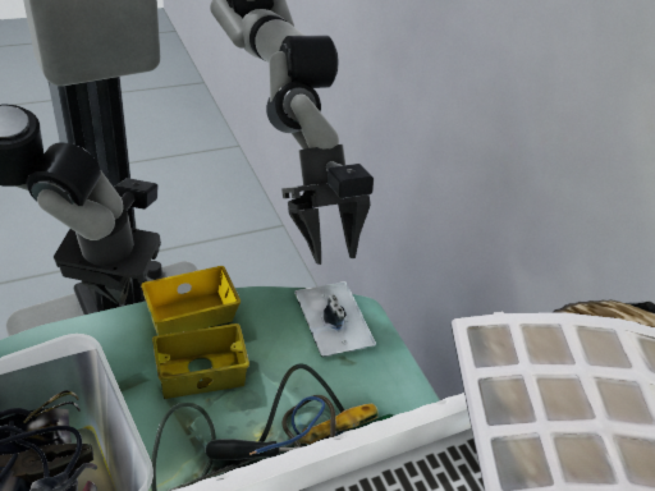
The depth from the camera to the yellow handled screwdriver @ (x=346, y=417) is 78.5 centimetres.
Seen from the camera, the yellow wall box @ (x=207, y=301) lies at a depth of 91.5 centimetres.
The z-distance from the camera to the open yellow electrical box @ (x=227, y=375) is 80.0 centimetres.
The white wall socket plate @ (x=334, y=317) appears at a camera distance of 90.2 centimetres.
